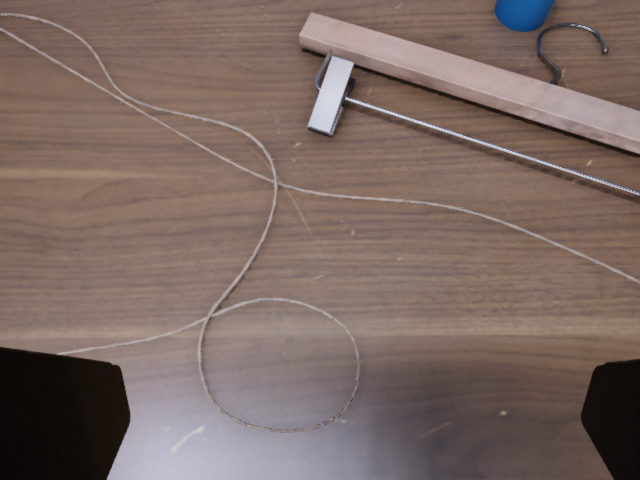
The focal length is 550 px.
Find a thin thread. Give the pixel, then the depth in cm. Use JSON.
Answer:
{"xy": [231, 418], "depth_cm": 30.2}

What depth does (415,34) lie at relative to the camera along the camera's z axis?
0.41 metres

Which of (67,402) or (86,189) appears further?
(86,189)

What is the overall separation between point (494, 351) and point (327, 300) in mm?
102

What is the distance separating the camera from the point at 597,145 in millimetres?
372

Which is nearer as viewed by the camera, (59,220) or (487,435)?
(487,435)

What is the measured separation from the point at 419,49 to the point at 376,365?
8.67 inches

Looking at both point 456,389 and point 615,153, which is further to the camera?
point 615,153

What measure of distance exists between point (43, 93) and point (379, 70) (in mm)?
238

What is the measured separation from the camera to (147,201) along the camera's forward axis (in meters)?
0.35

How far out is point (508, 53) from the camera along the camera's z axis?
15.82 inches

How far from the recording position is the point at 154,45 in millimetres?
403

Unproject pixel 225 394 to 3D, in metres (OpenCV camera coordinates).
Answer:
(-0.053, 0.087, 0.309)

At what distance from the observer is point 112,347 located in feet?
1.05

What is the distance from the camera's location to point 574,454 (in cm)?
29.8

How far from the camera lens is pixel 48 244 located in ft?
1.12

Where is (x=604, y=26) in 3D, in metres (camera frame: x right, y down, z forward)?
(0.214, -0.161, 0.412)

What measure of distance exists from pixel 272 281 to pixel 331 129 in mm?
110
